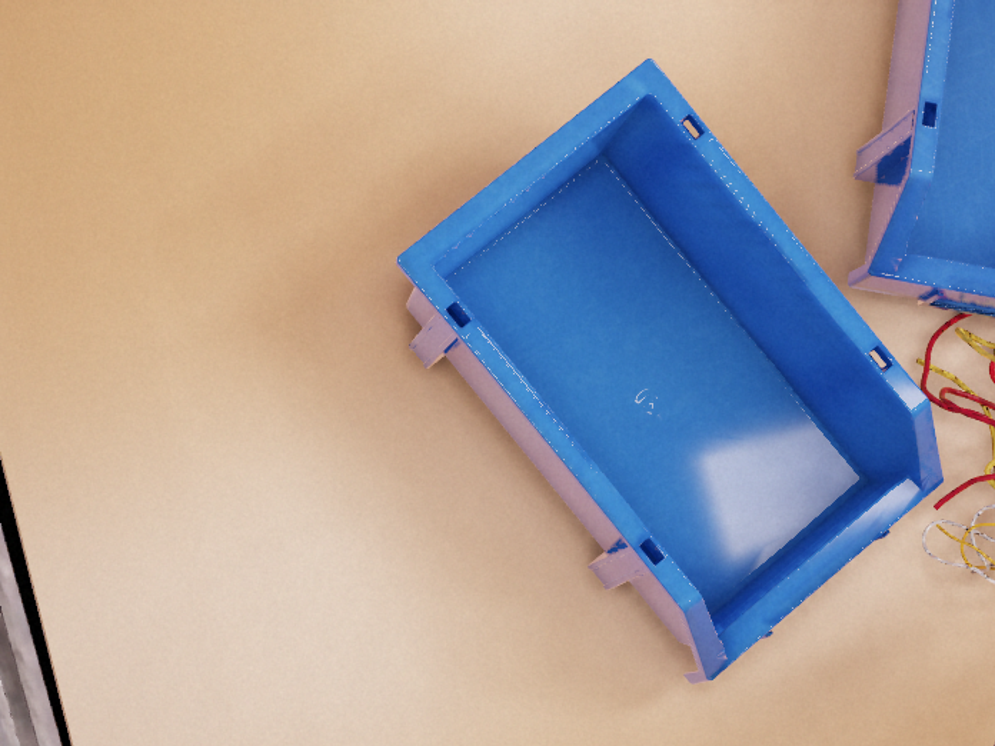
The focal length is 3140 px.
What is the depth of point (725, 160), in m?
1.44
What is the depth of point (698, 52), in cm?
156.0
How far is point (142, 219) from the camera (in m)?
1.50
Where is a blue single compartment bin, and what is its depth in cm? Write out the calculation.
Position in the image: (556, 299)
Endpoints: (505, 171), (832, 575)
Span in the image = √((832 − 505)² + (575 − 171)²) = 520 px
Physical span ≈ 24.7 cm
Depth = focal length × physical span ÷ span in the image = 3140 × 24.7 ÷ 520 = 149.2 cm
